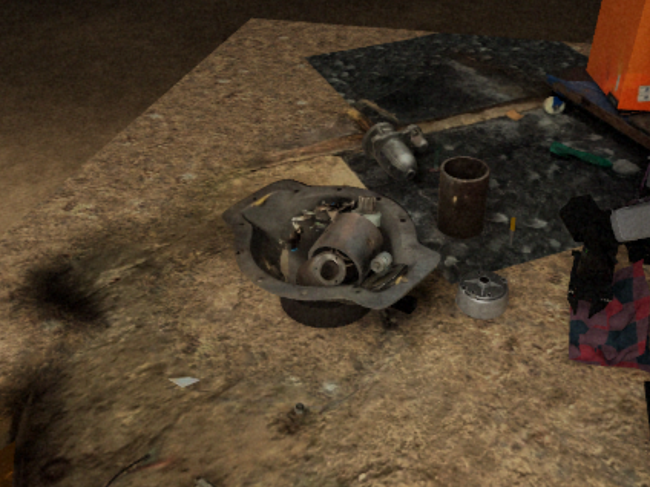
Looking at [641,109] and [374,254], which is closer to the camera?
[374,254]

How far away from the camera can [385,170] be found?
1.771 meters

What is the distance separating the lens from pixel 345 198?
1442mm

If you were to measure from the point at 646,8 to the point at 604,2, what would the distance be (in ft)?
1.008

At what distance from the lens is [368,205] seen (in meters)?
1.374

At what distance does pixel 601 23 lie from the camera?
188.1 centimetres

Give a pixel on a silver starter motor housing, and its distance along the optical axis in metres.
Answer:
[403,146], 1.754 metres

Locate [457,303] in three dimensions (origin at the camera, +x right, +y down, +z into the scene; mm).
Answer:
(269, 122, 1387)

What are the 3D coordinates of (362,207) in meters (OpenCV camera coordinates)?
(0.076, -0.073, 1.371)

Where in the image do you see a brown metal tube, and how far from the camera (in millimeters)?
(465, 224), 1538 millimeters

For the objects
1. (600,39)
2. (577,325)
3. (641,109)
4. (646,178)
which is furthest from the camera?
(600,39)

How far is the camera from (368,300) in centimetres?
118.8

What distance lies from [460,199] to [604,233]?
423 millimetres

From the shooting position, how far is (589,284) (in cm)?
125.4

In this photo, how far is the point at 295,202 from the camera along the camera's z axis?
4.787ft

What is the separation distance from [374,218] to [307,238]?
0.555 ft

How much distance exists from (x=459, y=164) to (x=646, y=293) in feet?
1.609

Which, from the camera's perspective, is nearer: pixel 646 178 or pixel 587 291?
pixel 587 291

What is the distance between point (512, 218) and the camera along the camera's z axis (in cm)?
161.7
